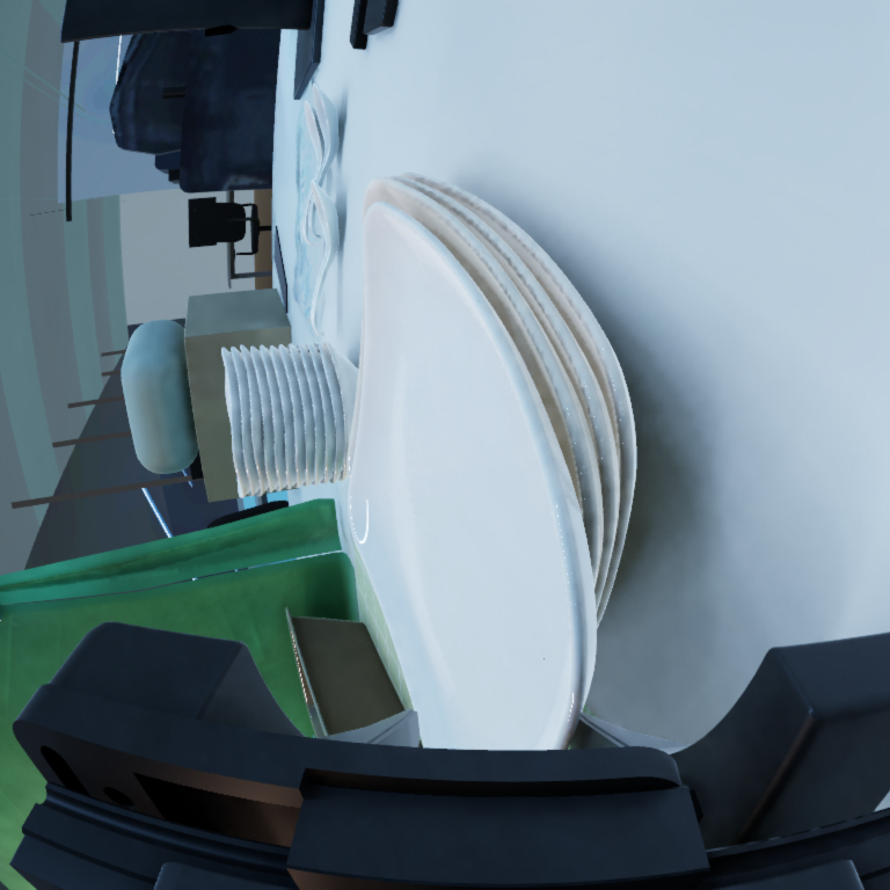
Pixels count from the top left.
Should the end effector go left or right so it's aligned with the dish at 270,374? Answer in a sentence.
The dish at 270,374 is positioned to the gripper's left.
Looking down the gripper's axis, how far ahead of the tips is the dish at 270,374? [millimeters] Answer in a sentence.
Counting only the direction the gripper points, the dish at 270,374 is ahead of the jaw tips by 314 mm.
